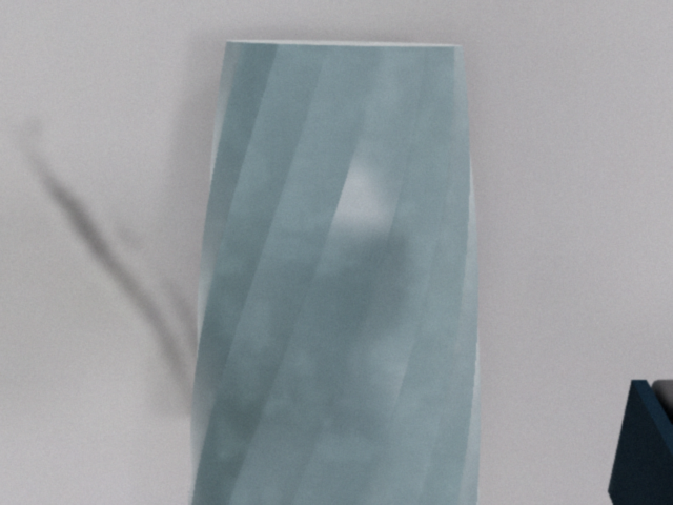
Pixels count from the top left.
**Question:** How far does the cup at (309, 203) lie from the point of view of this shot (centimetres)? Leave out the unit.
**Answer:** 17.5

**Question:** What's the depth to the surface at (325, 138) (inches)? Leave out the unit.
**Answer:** 6.8

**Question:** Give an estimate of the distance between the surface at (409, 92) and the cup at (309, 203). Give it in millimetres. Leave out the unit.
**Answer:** 33

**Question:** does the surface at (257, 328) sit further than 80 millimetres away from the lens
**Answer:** yep

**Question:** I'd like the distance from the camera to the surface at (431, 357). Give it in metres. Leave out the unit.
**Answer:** 0.188

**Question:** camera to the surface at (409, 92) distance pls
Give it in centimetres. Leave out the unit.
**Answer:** 17.4

